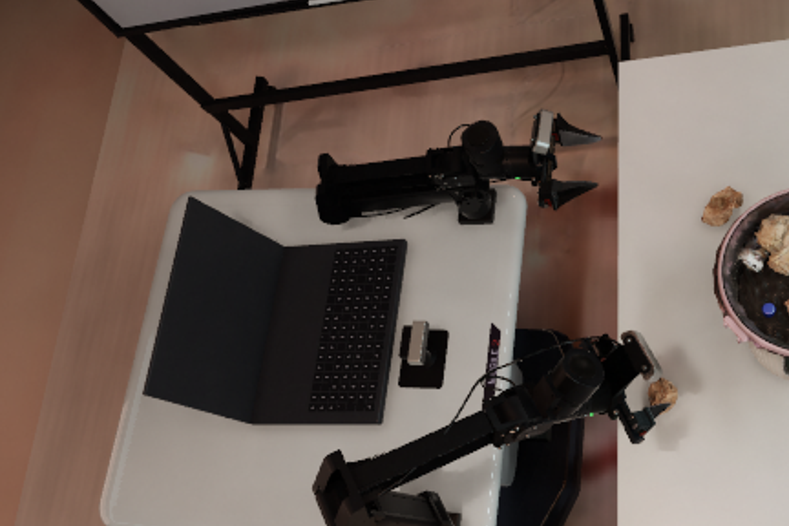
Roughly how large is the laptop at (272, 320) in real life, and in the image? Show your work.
Real size ≈ 39.4 cm
Edge pixels: (164, 298), (392, 345)
Apparent size = √((392 − 164)² + (345 − 298)²) = 233 px
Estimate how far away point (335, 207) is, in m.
1.539
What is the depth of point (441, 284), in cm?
159.6
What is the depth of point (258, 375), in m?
1.608
